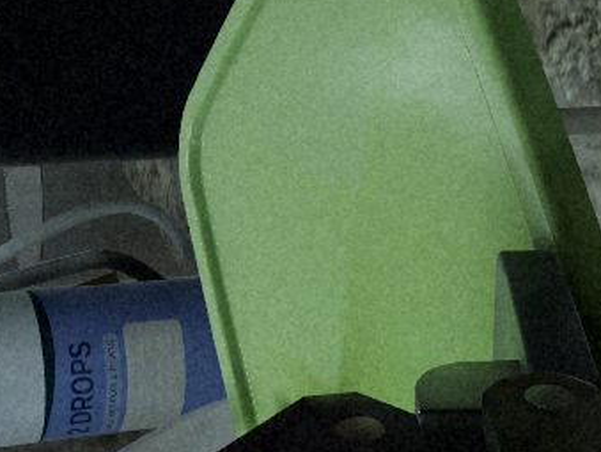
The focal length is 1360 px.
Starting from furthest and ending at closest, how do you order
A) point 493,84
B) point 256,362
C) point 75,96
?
point 75,96, point 256,362, point 493,84

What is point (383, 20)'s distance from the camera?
0.21m

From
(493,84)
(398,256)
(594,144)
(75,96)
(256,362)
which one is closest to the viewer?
(493,84)

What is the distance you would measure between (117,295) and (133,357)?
2.9 cm

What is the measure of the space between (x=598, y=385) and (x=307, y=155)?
10.5cm

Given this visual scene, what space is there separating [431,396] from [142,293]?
1.376ft

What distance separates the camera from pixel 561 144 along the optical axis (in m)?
0.17

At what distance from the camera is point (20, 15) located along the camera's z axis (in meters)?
0.46

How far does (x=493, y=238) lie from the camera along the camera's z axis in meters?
0.18

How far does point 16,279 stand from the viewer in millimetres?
560

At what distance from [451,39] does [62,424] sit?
37.4cm

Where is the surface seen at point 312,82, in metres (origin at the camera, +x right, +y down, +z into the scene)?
(0.002, -0.024, 0.228)

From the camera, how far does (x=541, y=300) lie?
0.15 m

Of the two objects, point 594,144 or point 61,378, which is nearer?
point 594,144

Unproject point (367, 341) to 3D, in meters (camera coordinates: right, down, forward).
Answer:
(0.011, 0.018, 0.214)

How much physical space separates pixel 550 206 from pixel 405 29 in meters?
0.05

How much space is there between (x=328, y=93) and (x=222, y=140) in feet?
0.15

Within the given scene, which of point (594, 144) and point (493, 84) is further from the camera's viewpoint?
point (594, 144)

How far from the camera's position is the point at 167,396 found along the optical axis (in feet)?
1.77

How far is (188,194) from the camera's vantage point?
0.903 ft

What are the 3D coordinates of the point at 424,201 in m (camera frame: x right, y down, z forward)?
(0.018, -0.004, 0.197)

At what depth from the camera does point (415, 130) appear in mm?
198

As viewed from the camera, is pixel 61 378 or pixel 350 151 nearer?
pixel 350 151
